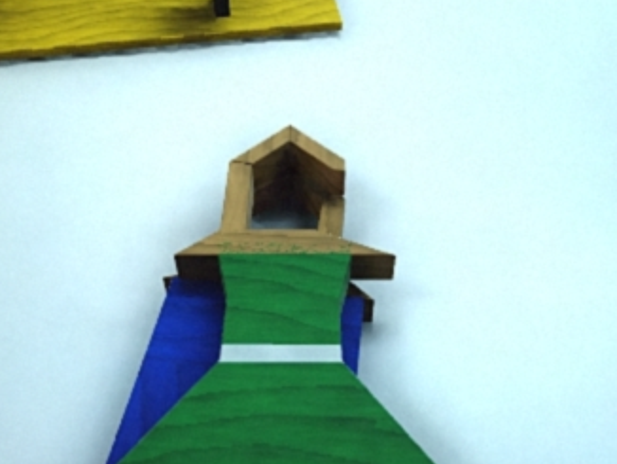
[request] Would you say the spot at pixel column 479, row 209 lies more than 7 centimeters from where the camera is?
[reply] Yes.
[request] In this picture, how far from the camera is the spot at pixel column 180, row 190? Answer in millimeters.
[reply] 144 millimeters.
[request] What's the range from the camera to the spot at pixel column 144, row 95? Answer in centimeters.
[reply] 16.7 centimeters.
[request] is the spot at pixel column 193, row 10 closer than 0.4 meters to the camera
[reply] Yes.
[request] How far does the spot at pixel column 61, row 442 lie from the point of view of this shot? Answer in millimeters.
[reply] 106 millimeters.
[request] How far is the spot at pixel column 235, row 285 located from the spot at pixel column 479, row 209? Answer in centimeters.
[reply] 5.9 centimeters.
